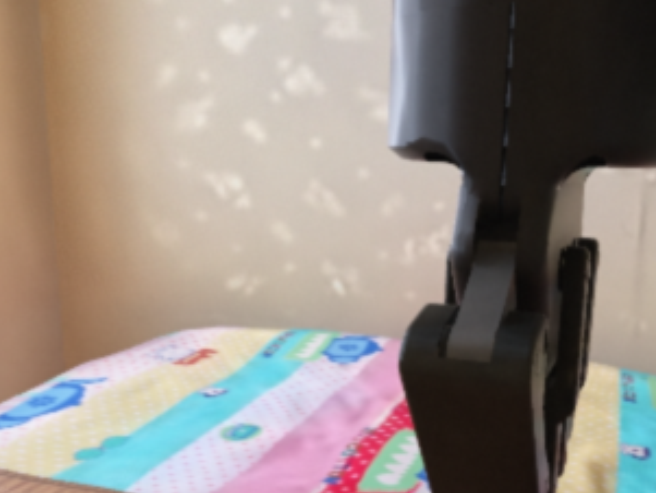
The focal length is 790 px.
Operator: From the viewpoint of this shot, is the surface at (181, 208) under 200 cm away? Return a boolean.
Robot: true
Operator: What distance separates the surface at (404, 136) from the camera? A rough figure will do.
Robot: 19 cm
Operator: Depth reading at the surface at (323, 461)? A rough figure will do.
Robot: 89 cm
Operator: distance camera the surface at (491, 35)
A rough figure will do.
Robot: 17 cm
Operator: Please report the distance between the lens and the surface at (561, 221). A rough figure will do.
Robot: 18 cm
Operator: Does the surface at (624, 203) fall at a range of less than 60 cm from the camera? Return a boolean.
Robot: false
